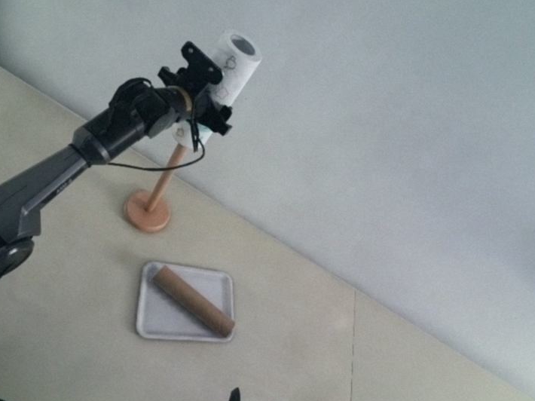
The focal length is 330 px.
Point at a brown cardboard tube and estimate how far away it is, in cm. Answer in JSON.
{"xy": [215, 314], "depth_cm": 87.0}
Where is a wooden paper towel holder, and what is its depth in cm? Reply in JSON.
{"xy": [142, 209], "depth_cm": 96.1}
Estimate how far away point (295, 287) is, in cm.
112.4
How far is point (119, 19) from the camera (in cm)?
80.9
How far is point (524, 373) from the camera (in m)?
1.349
